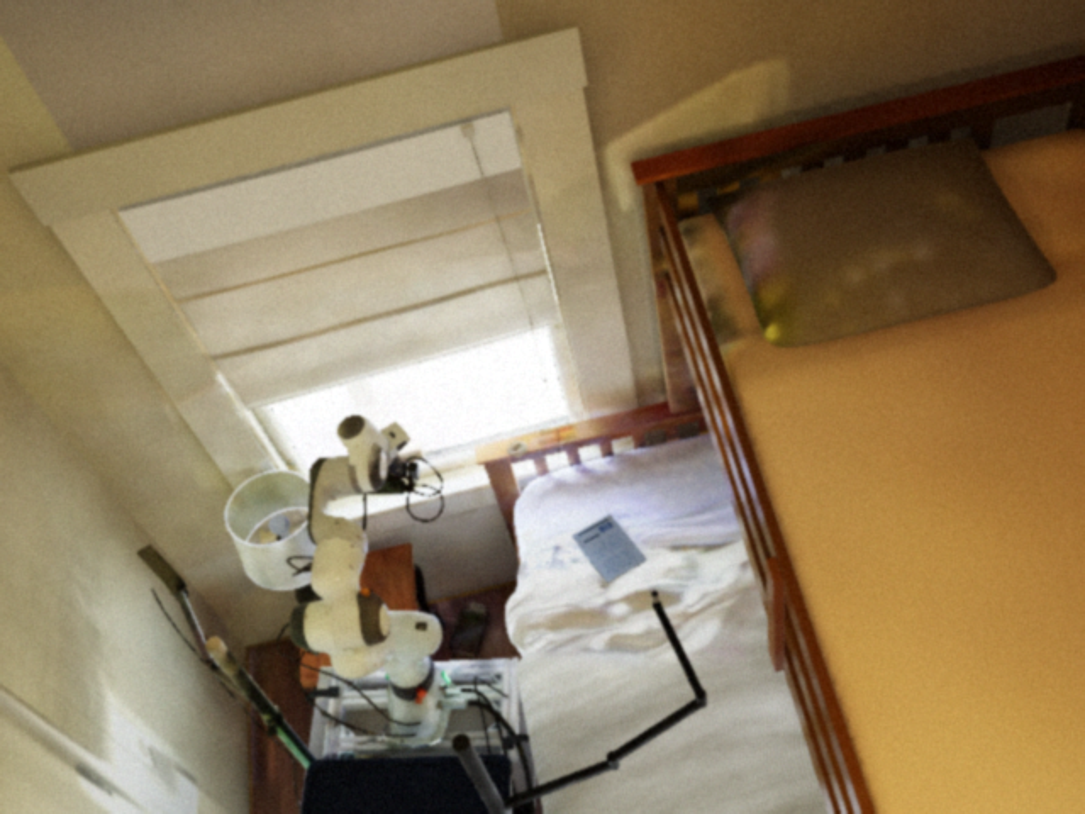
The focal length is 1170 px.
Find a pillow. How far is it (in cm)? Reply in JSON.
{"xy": [851, 241], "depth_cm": 236.4}
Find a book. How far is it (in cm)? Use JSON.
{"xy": [597, 546], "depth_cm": 318.4}
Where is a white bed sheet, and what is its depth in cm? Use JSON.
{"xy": [682, 470], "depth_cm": 332.1}
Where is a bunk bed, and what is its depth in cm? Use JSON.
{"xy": [995, 99], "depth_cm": 256.4}
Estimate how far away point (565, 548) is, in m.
3.19
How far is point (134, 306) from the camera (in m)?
2.75
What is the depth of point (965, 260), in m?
2.31
